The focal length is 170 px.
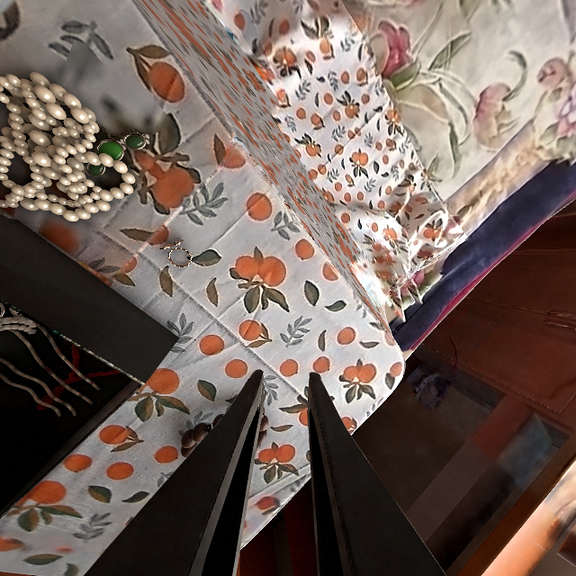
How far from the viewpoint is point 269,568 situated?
103.0 cm

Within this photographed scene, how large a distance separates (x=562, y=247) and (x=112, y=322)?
5.846 ft

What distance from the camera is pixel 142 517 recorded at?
3.5 cm

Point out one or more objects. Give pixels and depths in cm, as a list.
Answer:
- cabinet [474, 465]: 68.4 cm
- white pearl strand [59, 209]: 11.8 cm
- white pearl necklace [15, 125]: 10.3 cm
- green pendant necklace [115, 147]: 11.7 cm

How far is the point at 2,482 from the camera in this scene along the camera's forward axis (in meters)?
0.117

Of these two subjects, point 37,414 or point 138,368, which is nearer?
point 138,368

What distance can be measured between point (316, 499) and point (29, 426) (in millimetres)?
238

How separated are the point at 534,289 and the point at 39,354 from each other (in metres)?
1.642

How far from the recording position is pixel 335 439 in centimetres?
5.3

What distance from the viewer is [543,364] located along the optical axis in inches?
28.29

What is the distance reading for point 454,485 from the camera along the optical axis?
686mm

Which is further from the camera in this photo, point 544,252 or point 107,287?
point 544,252

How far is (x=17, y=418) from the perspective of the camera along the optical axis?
13.9cm

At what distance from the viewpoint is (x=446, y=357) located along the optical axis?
3.198 ft

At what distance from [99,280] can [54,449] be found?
0.147m

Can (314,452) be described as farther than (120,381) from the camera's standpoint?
No

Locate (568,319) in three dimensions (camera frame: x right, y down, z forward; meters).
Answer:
(1.223, 0.135, 0.759)

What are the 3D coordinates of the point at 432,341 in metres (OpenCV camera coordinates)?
(0.886, 0.329, 1.068)
